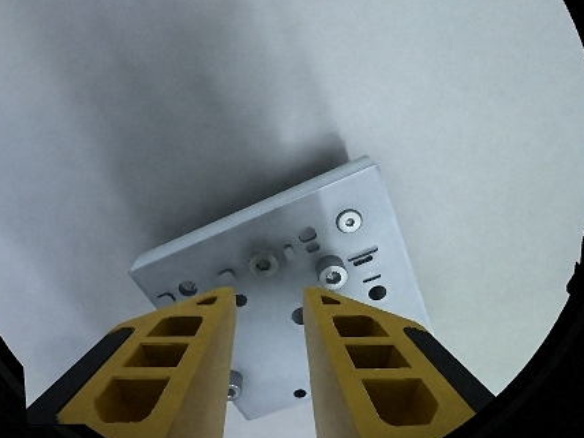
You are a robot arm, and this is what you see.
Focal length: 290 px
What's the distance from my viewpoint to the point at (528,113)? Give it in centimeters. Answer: 15.2 cm
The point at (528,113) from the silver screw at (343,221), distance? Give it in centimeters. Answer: 11.4 cm
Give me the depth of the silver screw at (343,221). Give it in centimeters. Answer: 12.1 cm
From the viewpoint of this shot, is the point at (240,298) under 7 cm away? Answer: no
